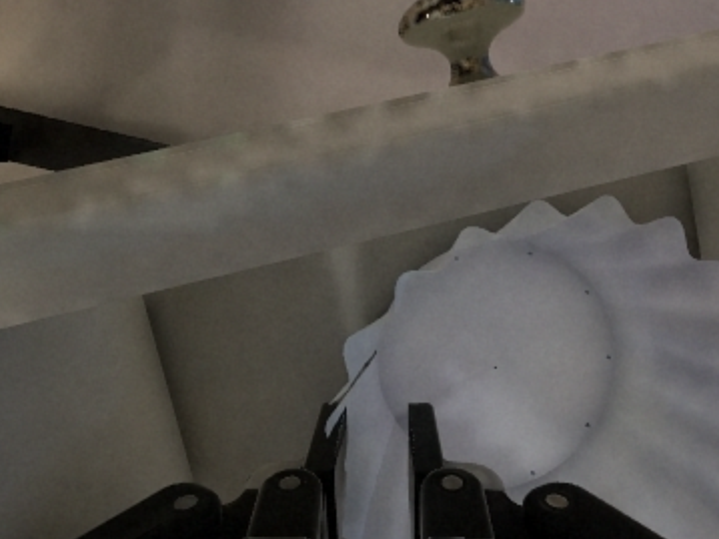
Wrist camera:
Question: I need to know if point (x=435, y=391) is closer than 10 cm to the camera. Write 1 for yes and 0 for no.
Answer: 0

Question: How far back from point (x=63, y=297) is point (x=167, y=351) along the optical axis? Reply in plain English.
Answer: 13.0 cm behind.

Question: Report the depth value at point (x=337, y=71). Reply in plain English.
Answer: Maybe 87.5 cm.

